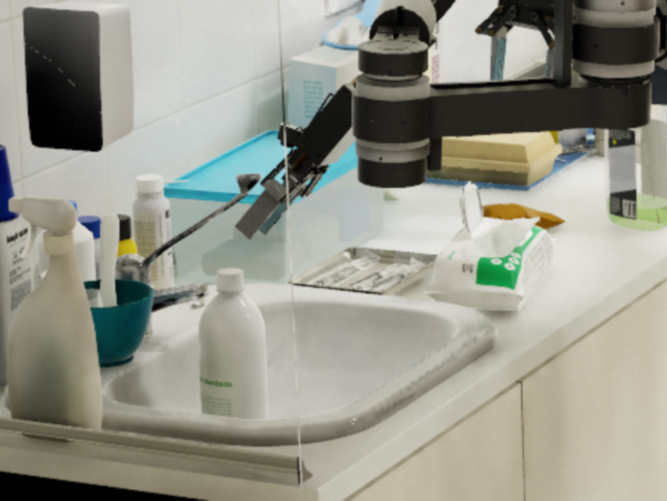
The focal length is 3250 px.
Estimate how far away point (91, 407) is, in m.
3.670
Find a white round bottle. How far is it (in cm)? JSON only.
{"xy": [235, 344], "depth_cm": 386.5}
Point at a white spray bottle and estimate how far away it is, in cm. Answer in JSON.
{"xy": [42, 394], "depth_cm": 366.9}
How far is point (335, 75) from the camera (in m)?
4.513
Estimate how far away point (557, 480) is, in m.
4.080
